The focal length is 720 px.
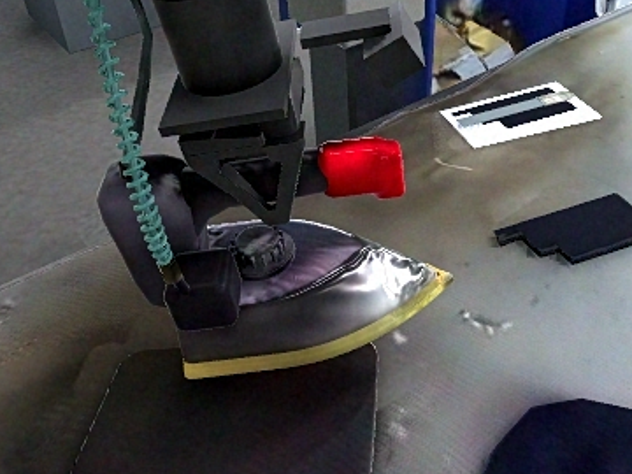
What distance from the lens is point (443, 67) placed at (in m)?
2.276

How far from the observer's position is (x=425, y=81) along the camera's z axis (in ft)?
6.374

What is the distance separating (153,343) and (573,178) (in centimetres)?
43.2

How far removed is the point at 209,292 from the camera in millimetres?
425

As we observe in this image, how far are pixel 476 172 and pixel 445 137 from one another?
71 mm

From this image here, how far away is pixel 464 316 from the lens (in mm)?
577

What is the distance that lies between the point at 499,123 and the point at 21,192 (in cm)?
171.9

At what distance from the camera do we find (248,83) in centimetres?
37.2

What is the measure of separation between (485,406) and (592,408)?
0.073 m

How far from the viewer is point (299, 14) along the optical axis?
112.8 centimetres

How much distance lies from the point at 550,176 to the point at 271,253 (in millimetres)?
364

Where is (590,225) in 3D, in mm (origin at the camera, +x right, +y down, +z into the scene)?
(249, -10, 640)

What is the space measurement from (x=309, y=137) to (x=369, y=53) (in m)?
1.058

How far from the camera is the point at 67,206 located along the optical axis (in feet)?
6.794

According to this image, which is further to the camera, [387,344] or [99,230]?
[99,230]

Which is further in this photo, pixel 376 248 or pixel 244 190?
pixel 376 248

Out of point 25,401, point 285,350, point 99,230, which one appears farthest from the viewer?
point 99,230

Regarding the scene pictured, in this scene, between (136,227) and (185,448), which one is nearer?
(136,227)

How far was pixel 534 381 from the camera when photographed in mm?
525

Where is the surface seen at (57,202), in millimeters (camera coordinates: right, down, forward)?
(-741, -100, 2087)

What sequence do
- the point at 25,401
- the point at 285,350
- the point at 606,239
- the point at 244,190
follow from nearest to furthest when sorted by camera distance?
the point at 244,190
the point at 285,350
the point at 25,401
the point at 606,239

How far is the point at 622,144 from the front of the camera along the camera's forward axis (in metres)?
0.746

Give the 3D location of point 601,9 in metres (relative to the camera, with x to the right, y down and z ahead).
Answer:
(0.846, -0.674, 2.067)
